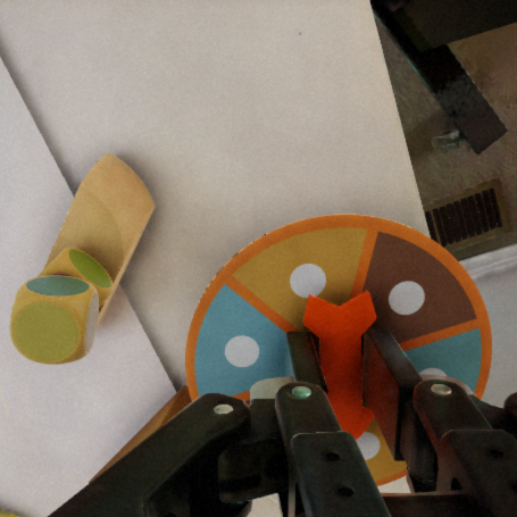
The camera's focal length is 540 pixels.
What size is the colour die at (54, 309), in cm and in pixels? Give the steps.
True size ≈ 2.6 cm
Opposite edges: (54, 274), (54, 364)
Apparent size = 364 - 274 = 90 px
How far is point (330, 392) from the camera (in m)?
0.17
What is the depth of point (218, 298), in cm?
16.5
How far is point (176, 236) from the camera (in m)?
0.20
